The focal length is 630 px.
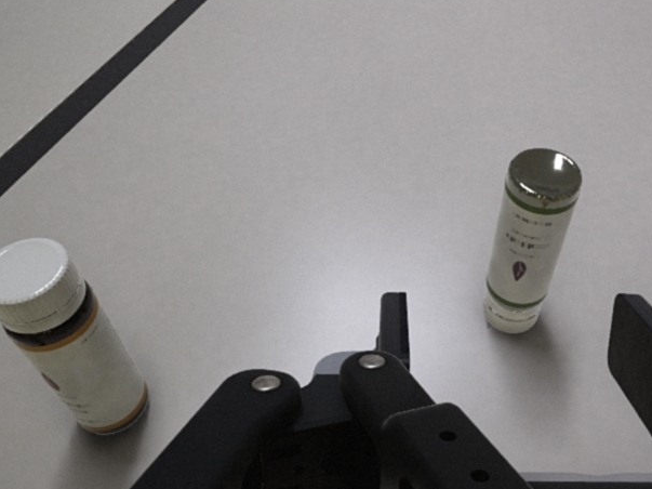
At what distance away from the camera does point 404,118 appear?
1.096ft

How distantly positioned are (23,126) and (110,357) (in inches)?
7.51

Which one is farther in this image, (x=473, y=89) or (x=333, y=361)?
(x=473, y=89)

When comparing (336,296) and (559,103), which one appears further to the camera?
(559,103)

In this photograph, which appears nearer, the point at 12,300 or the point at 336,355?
the point at 336,355

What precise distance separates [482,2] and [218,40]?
17.4 cm

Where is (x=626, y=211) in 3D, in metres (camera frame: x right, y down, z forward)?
(0.141, -0.015, 0.281)

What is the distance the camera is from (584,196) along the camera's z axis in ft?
0.949

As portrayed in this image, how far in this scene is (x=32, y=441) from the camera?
235 mm

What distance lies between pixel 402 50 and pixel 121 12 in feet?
0.599

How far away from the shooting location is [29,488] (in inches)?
8.87

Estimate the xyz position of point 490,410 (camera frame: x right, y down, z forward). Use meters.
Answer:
(0.060, 0.060, 0.226)

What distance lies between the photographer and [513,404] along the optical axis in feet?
0.744

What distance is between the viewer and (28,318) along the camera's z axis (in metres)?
0.179

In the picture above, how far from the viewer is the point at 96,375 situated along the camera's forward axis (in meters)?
0.207

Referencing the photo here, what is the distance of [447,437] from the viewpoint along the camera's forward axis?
9.1 cm

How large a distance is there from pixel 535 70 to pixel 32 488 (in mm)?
311
